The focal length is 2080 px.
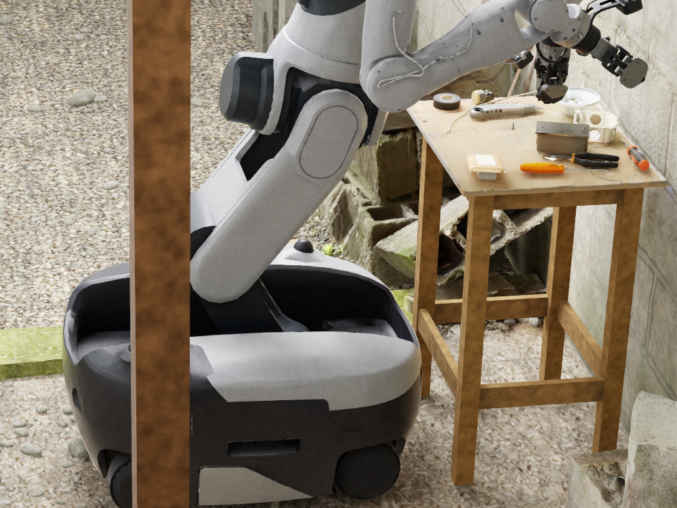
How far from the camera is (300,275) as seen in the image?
4.50m

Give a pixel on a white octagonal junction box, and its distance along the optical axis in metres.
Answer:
[610, 124], 4.375 metres

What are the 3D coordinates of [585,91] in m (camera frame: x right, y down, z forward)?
(0.533, -0.350, 4.483)

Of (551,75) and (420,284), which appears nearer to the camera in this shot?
(551,75)

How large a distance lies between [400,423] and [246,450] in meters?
0.33

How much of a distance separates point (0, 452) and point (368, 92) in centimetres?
126.8

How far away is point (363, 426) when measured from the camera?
4177mm

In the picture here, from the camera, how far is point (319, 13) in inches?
157.82

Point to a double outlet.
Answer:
(487,161)

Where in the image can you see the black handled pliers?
(585, 158)

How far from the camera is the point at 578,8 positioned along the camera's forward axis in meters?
3.88

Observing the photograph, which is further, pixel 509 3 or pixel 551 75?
pixel 551 75

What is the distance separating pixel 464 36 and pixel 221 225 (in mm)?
656

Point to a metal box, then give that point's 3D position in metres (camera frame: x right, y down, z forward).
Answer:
(543,144), at (0.419, -0.224, 4.248)

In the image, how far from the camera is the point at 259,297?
4.25 meters

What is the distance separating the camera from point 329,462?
4189 millimetres

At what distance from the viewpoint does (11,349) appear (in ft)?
15.85

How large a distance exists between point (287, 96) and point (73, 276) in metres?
1.46

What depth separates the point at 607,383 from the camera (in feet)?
14.34

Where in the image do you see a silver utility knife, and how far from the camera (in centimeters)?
(513, 107), 443.4 centimeters

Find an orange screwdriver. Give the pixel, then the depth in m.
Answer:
[555,168], 4.150 m

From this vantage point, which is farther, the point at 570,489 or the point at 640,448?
the point at 570,489

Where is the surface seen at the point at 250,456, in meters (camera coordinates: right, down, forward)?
(-0.176, 0.402, 4.133)
